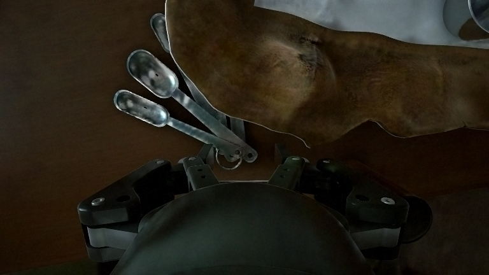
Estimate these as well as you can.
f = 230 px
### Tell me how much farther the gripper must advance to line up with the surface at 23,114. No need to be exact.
1 cm

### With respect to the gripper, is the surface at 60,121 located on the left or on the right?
left

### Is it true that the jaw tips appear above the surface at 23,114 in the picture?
no

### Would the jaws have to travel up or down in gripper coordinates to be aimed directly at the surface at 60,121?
up

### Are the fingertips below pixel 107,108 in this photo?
yes

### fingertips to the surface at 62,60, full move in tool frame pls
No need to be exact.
15 cm left; 8 cm up; 1 cm forward

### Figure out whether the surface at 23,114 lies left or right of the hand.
left

